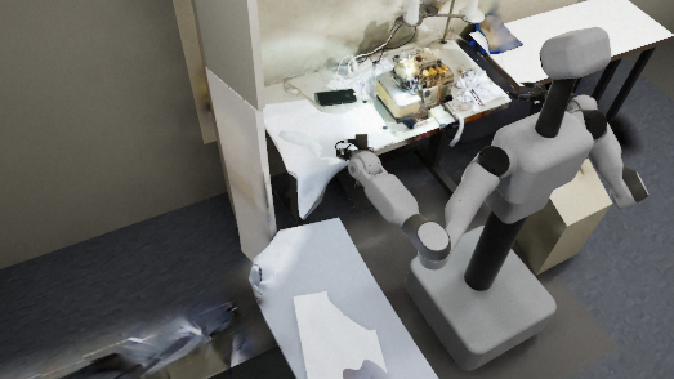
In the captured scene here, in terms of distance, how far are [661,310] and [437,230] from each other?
1783mm

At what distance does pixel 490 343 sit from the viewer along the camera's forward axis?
7.532 feet

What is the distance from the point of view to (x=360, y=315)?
2001 mm

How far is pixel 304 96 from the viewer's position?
2.511 metres

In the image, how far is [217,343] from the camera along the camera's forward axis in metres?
2.519

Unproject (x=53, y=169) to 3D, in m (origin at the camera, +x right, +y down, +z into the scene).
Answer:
(-1.203, -0.084, 2.430)

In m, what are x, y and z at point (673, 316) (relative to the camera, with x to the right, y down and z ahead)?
(1.618, 0.611, 2.678)

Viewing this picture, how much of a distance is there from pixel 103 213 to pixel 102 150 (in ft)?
1.362

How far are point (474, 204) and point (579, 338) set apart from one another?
135.4cm

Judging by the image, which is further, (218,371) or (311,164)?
(218,371)

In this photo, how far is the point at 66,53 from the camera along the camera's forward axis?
208.1cm

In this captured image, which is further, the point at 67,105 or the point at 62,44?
the point at 67,105

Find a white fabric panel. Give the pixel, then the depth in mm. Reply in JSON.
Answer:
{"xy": [324, 321], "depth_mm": 1960}

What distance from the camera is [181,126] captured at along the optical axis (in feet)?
8.455

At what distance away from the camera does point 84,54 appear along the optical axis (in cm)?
211.6

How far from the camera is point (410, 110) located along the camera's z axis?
239.7 centimetres

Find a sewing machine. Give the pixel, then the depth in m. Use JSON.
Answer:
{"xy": [424, 68], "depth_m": 2.362}

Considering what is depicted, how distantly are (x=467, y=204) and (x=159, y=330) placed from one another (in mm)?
1603

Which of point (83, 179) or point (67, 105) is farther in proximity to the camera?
point (83, 179)
